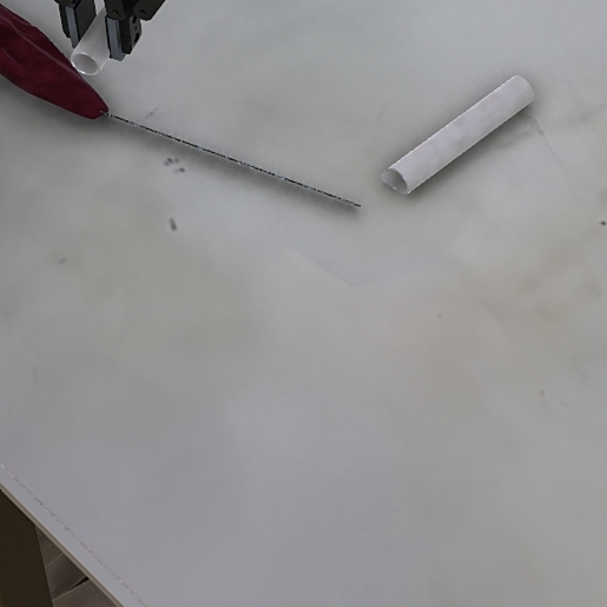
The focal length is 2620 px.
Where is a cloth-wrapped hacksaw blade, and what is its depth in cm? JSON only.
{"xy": [28, 68], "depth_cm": 160.4}
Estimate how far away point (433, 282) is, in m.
1.53
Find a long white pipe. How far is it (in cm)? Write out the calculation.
Location: (456, 139)
Edges: (390, 186), (529, 84)
Span in pixels = sqrt((529 - 390)**2 + (186 - 84)**2) = 172 px
Real span ~ 11.0 cm
Depth = focal length * real span / span in pixels = 2620 * 11.0 / 172 = 167.6 cm
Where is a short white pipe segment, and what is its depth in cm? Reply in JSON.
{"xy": [86, 51], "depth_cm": 153.4}
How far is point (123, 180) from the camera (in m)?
1.57
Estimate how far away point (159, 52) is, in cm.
164.8
